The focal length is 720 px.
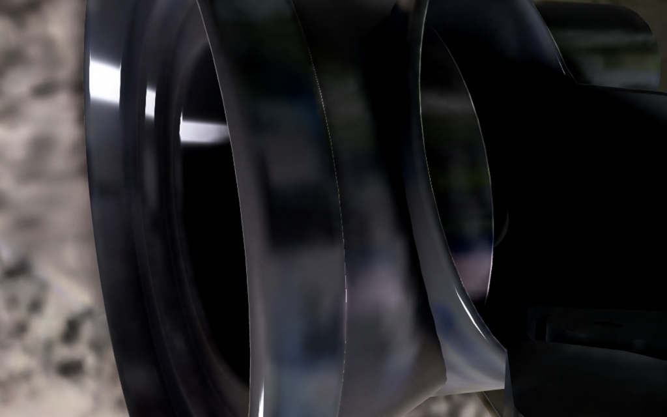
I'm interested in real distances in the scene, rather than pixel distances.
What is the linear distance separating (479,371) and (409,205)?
1.19 inches

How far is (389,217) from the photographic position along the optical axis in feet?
0.282

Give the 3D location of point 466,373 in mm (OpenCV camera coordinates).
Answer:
(20, 24, 105)

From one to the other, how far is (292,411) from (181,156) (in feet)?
0.262

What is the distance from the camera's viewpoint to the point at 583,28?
0.159m

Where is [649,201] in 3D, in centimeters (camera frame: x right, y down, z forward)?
(6.1, -0.1, 13.8)

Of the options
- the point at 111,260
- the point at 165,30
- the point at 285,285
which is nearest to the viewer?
the point at 285,285

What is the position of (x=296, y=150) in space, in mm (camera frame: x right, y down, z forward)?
(-4, -6, 74)

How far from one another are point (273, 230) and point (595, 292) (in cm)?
9.4

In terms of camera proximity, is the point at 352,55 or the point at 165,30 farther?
the point at 165,30

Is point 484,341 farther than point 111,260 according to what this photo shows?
No

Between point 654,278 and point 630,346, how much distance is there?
6.8cm

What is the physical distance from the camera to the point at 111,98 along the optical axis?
6.00 inches

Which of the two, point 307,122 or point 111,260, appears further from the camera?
point 111,260

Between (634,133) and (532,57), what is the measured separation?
0.080ft

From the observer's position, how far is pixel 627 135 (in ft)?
0.455

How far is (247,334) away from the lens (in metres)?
0.139

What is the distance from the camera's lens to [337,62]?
0.086 metres

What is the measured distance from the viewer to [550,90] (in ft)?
0.469

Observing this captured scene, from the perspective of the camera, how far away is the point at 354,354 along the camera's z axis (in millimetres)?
85

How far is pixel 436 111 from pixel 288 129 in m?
0.028

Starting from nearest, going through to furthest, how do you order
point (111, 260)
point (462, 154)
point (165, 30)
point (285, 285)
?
point (285, 285), point (462, 154), point (165, 30), point (111, 260)

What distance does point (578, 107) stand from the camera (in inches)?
5.61
